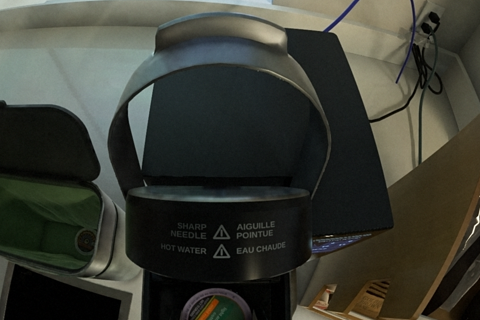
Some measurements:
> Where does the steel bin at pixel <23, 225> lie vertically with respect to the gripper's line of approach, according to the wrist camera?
up 0.2 cm
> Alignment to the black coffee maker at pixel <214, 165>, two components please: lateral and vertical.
left 0.1 cm; up 11.4 cm
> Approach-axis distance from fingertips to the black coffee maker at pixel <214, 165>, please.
about 2.2 cm
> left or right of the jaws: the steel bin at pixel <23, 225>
left
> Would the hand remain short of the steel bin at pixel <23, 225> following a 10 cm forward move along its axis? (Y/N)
Y
